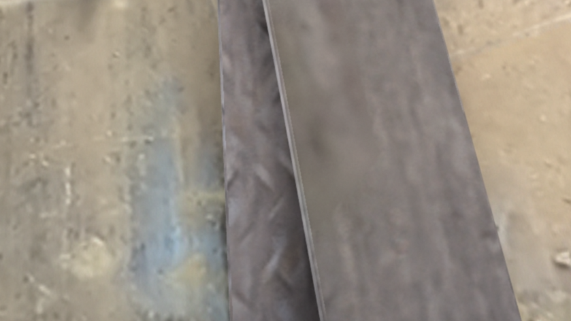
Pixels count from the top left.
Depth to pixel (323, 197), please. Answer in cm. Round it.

15 centimetres

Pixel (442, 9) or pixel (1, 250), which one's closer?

Pixel (1, 250)

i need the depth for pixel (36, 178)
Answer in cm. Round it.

21 centimetres

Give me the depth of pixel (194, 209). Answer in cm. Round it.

21 centimetres

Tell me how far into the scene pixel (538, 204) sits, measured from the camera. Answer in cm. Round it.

21 centimetres

